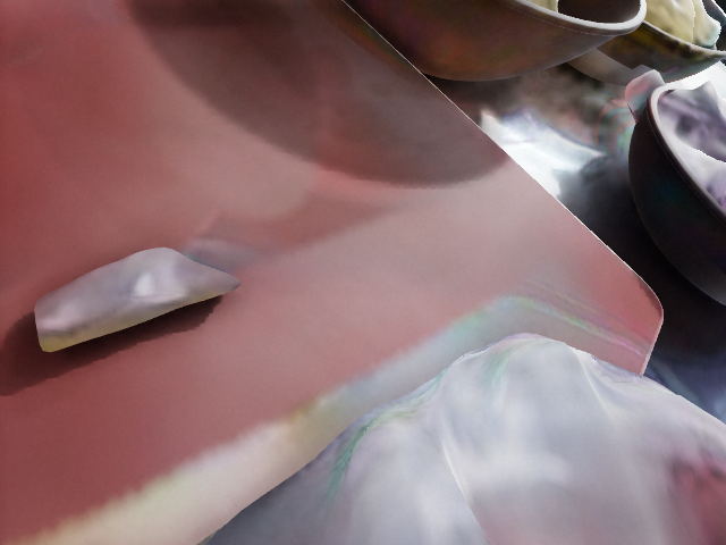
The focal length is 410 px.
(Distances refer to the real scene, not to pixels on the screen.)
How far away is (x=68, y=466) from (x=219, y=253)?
55 mm

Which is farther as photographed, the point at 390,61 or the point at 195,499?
the point at 390,61

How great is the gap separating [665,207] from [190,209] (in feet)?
0.67

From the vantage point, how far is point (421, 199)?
14.6 cm

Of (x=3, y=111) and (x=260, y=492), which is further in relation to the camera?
(x=3, y=111)

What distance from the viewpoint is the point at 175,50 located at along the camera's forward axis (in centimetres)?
13.9

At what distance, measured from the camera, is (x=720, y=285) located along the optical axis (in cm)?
18.6

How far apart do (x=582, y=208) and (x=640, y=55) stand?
0.378 ft

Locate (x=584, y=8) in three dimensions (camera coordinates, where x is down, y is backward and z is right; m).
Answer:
(-0.145, -0.227, 0.122)

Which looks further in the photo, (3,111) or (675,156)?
(675,156)

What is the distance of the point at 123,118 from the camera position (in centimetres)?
11.9

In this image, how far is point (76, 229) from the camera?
9.9 cm

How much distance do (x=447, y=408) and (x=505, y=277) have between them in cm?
8.1

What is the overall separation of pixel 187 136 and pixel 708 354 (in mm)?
246

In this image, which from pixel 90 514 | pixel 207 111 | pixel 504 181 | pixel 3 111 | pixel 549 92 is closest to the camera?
pixel 90 514

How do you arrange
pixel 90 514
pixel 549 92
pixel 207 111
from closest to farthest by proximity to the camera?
pixel 90 514
pixel 207 111
pixel 549 92

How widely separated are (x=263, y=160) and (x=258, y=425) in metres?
0.08

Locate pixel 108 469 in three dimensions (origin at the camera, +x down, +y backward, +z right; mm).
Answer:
(38, -80, -49)

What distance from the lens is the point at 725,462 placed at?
0.10m

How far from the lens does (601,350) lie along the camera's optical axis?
5.57 inches

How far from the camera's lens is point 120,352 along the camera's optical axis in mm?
90

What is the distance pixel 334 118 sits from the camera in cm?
15.0

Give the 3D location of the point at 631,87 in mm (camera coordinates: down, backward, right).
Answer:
(-103, -230, 150)
